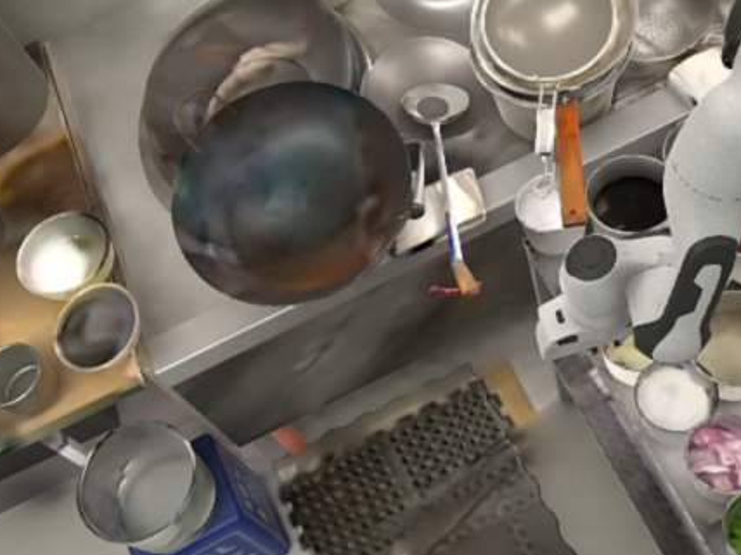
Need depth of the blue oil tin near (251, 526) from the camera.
215 centimetres
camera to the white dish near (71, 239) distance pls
193 centimetres
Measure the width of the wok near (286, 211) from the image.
43 centimetres
